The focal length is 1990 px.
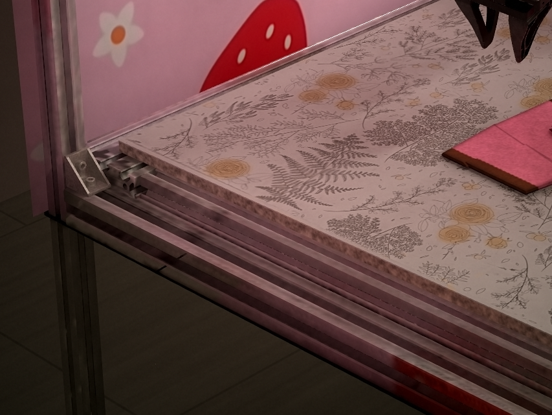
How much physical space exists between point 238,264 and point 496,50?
449mm

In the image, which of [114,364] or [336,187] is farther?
[114,364]

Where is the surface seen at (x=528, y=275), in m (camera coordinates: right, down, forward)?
(0.213, 0.057, 1.681)

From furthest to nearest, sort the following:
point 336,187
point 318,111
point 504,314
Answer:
point 318,111
point 336,187
point 504,314

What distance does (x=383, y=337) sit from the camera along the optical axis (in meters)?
1.68

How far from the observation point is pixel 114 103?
6.468 feet

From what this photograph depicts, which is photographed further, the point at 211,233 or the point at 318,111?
the point at 318,111

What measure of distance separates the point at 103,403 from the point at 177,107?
0.32 metres

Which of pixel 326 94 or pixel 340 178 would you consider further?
pixel 326 94

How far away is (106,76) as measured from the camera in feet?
6.41

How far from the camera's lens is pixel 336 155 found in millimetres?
1882

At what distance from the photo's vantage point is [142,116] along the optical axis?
200.5cm

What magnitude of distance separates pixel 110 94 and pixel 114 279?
1.24 m

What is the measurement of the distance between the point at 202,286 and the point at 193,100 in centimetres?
28.6

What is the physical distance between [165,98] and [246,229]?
277 mm

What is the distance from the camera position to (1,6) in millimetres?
3271

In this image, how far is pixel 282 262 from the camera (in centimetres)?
177.2

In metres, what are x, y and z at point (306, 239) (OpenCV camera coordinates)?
(0.027, 0.028, 1.767)

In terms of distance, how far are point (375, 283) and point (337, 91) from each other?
0.36 metres

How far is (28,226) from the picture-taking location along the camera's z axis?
3337 mm

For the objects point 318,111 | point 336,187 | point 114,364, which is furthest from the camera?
point 114,364

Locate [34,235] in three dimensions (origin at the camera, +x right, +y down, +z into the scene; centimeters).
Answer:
(-40.1, 4.6, 331.2)

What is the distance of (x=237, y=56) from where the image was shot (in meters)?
2.08
